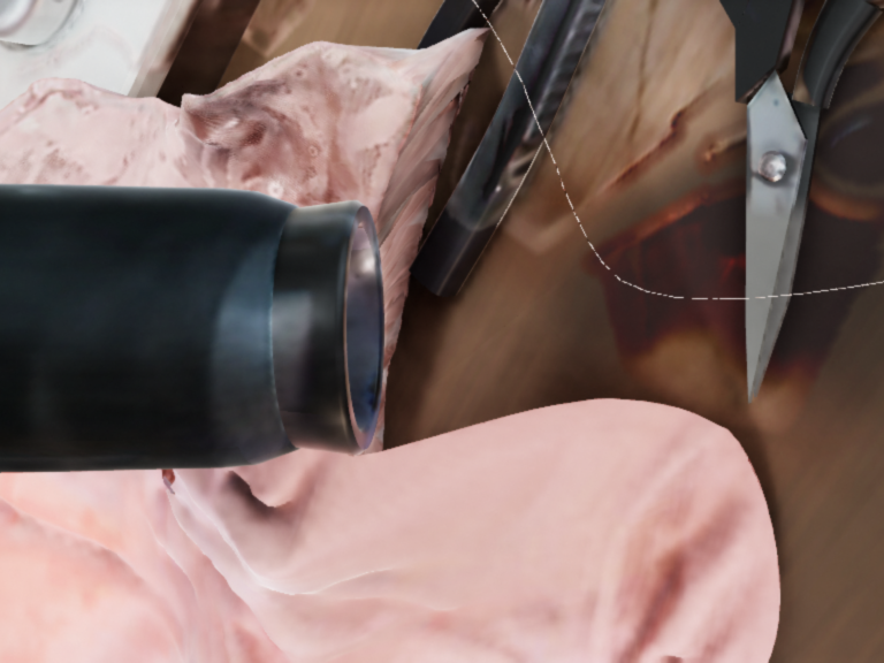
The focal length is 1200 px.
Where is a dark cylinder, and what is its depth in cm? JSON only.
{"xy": [259, 312], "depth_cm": 15.9}
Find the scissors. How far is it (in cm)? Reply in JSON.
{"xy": [770, 136], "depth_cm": 34.7}
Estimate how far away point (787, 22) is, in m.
0.340
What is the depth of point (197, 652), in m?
0.365
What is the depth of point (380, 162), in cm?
35.8
